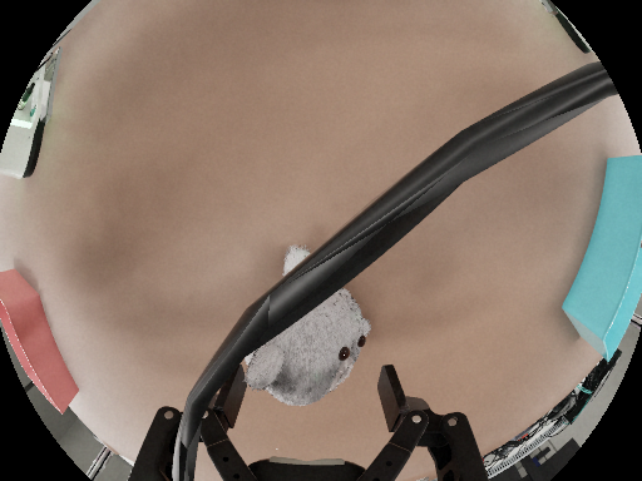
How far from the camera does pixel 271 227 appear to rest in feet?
0.578

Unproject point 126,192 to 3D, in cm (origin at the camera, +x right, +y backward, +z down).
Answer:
(-19.4, -16.7, -4.8)

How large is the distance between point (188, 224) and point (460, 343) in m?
0.302

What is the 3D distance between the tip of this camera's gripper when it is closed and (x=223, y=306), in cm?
10.1

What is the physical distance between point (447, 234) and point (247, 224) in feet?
0.551

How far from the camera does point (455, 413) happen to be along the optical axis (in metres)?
0.073

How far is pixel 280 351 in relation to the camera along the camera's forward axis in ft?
0.359

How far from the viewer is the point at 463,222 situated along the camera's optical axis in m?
0.176

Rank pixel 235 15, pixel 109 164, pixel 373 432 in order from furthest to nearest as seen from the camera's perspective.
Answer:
pixel 373 432
pixel 109 164
pixel 235 15

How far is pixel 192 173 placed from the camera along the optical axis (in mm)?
166

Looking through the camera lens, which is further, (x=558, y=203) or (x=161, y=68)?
(x=558, y=203)

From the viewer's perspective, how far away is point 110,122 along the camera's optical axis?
149 mm

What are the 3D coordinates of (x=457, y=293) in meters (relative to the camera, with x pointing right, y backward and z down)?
(0.132, -0.191, 0.052)

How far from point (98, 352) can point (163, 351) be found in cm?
18.9

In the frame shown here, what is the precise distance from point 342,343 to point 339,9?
0.273 meters

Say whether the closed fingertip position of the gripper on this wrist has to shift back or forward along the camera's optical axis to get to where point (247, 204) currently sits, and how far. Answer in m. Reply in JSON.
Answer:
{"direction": "forward", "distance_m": 0.037}

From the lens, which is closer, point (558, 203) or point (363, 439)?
point (558, 203)

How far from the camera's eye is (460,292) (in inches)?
7.51

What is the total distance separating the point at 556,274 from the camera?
19.2 cm

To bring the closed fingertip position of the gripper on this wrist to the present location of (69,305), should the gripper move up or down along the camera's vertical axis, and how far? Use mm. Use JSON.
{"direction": "down", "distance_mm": 25}

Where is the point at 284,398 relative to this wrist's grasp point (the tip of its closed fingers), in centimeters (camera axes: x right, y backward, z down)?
(-1.5, 2.1, 1.5)

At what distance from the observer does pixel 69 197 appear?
164mm

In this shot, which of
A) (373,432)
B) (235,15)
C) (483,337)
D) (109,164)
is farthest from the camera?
(373,432)

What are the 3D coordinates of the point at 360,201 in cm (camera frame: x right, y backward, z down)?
(3.0, -17.2, -3.0)

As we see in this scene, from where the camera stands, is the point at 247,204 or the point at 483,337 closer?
the point at 247,204

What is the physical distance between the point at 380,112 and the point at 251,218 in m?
0.133

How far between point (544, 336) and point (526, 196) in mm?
247
